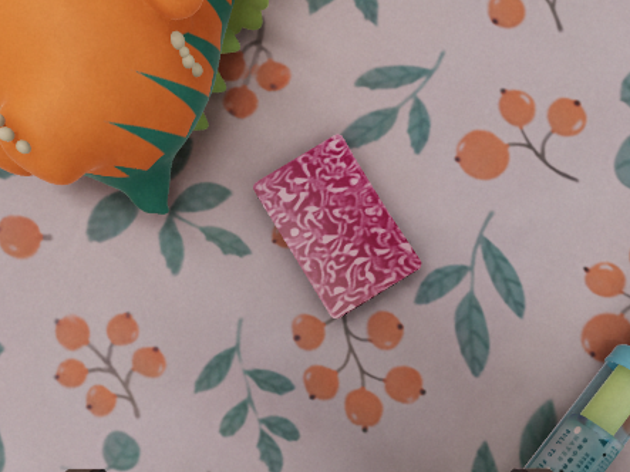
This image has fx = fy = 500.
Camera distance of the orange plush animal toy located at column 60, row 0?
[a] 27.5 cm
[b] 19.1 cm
b
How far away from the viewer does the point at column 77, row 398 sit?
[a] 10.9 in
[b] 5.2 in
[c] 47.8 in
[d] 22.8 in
a
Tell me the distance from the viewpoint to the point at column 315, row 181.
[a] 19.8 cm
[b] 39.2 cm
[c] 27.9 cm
c
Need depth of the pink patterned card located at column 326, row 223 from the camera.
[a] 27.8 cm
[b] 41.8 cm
a
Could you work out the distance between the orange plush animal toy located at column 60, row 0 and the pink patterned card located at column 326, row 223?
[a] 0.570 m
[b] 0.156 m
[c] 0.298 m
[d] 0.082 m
b
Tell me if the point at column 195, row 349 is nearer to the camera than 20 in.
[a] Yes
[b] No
a
